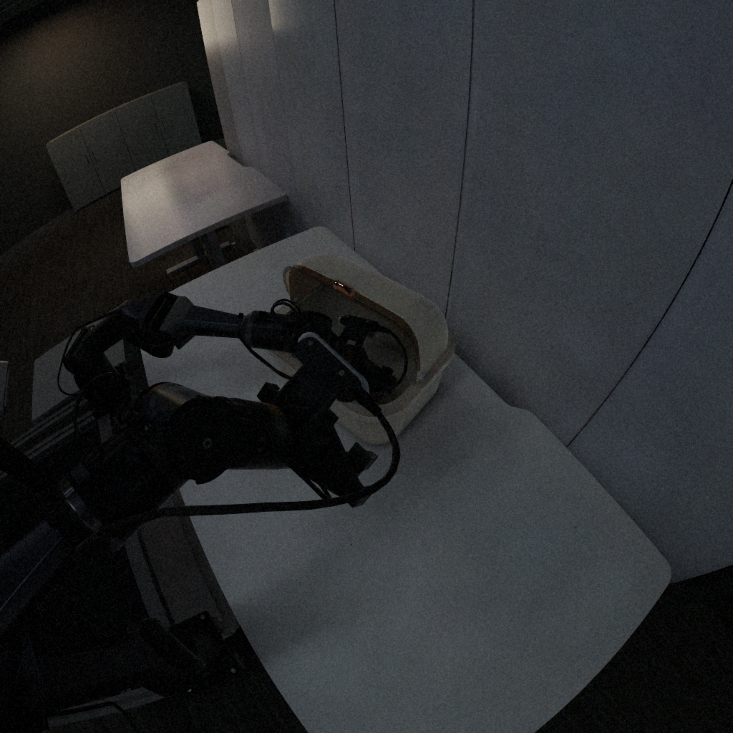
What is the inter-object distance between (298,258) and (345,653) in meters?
1.03

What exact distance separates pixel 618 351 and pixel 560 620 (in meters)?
0.46

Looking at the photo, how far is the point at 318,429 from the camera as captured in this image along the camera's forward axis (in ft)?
1.04

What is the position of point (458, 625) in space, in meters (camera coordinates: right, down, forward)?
(0.149, 0.420, 0.485)

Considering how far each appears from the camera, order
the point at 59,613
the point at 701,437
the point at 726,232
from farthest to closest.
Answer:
the point at 59,613 → the point at 701,437 → the point at 726,232

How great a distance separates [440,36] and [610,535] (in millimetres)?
928

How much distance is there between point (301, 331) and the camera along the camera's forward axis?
0.52 m

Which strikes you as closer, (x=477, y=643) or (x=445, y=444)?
(x=477, y=643)

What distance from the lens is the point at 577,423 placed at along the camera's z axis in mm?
611

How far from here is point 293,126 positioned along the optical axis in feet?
3.34

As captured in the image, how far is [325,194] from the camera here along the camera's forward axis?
3.526ft

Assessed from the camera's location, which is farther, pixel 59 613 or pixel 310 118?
pixel 310 118

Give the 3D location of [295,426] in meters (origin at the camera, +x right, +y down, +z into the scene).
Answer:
(-0.059, 0.051, 0.304)

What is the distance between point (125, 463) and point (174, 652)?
32.4 cm

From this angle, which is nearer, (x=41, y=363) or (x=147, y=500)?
(x=147, y=500)

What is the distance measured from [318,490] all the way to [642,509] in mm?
636

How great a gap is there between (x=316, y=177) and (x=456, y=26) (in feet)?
2.46

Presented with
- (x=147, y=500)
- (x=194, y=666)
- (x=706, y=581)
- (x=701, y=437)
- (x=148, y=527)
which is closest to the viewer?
(x=147, y=500)

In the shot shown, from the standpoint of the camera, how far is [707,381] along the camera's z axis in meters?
0.34

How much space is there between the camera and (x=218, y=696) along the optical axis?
2.882ft

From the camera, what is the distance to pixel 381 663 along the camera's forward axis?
453mm

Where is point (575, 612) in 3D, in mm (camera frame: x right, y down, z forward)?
(363, 426, 468)

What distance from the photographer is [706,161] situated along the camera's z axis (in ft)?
0.73
